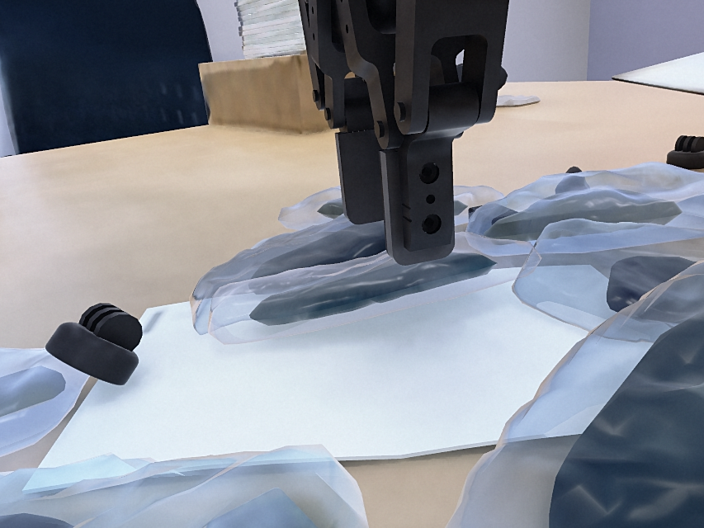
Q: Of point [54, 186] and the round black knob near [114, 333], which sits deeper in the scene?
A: Point [54, 186]
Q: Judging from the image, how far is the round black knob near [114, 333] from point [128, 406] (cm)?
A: 2.3 centimetres
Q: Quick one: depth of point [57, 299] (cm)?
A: 27.6 centimetres
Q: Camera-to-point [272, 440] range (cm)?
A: 15.1 centimetres
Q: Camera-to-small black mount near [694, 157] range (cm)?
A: 38.6 centimetres
